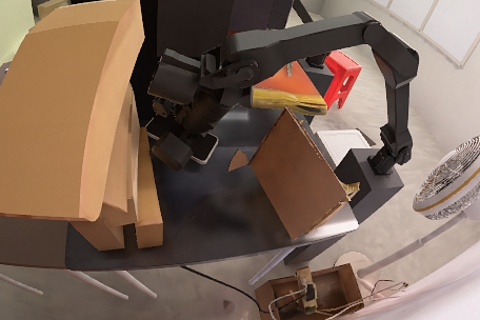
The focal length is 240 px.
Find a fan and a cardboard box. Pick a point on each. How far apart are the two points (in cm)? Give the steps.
Fan: pixel (465, 187), depth ≈ 45.1 cm
Cardboard box: pixel (296, 179), depth ≈ 35.7 cm
Difference in the image plane ≈ 47.2 cm
Depth difference = 45.1 - 35.7 = 9.4 cm
Distance = √(difference in the image plane² + depth difference²) = √(47.2² + 9.4²) = 48.1 cm
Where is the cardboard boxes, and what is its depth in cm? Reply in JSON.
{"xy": [85, 62], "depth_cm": 14.0}
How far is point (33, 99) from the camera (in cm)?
11.8
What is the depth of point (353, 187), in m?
0.352
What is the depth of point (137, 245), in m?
0.345
